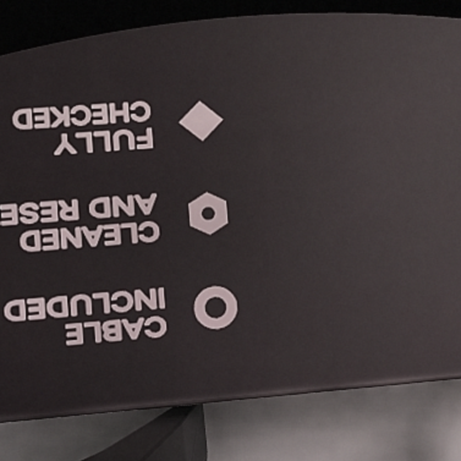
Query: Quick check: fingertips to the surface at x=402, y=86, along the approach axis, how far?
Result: 1.3 cm
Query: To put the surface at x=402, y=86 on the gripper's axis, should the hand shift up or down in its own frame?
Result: up
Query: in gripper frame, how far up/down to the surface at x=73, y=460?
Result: down 2.1 cm
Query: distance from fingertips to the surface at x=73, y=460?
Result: 6.6 cm
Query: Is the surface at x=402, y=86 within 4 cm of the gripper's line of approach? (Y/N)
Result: N
